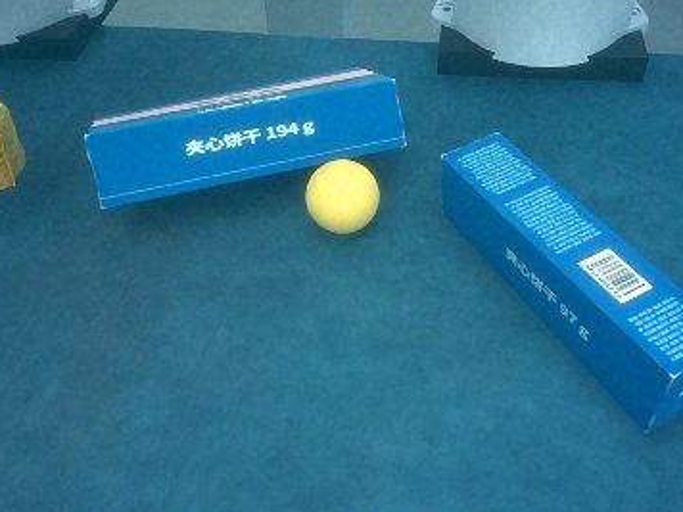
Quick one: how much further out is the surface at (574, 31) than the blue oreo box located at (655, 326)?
approximately 8.6 in
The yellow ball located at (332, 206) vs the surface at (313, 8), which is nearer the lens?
the yellow ball located at (332, 206)
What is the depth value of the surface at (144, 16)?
approximately 88.4 in
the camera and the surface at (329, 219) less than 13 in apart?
no
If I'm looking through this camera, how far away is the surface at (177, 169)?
approximately 18.9 in
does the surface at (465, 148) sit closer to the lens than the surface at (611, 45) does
yes
